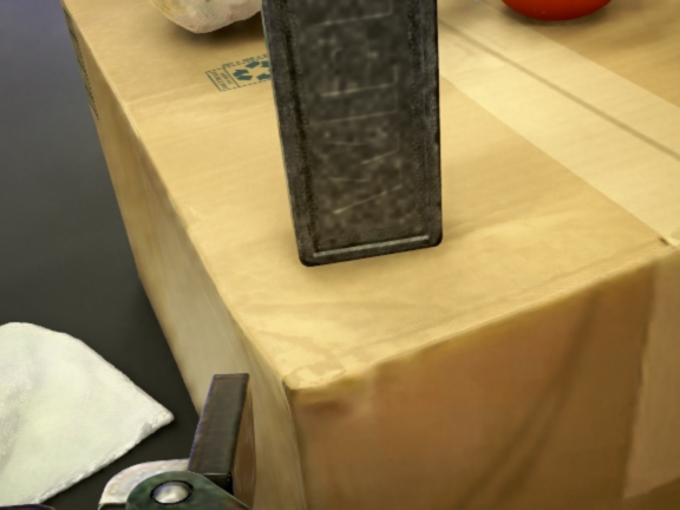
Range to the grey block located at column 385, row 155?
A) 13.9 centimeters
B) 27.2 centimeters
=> B) 27.2 centimeters
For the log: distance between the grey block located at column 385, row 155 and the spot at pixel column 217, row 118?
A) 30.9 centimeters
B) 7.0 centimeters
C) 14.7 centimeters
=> C) 14.7 centimeters
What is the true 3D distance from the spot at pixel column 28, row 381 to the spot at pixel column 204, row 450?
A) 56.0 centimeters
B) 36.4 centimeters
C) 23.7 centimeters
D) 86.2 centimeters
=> A) 56.0 centimeters
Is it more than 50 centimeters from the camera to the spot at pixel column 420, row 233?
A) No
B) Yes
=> A) No
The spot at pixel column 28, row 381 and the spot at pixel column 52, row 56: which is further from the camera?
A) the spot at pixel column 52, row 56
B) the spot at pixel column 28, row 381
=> A) the spot at pixel column 52, row 56
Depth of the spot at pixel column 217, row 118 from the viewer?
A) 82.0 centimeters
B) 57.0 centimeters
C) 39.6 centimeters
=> C) 39.6 centimeters
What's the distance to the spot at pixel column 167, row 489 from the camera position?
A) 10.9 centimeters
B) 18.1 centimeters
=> A) 10.9 centimeters
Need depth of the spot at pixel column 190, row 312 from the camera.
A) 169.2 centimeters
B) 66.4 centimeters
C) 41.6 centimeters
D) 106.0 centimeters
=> C) 41.6 centimeters
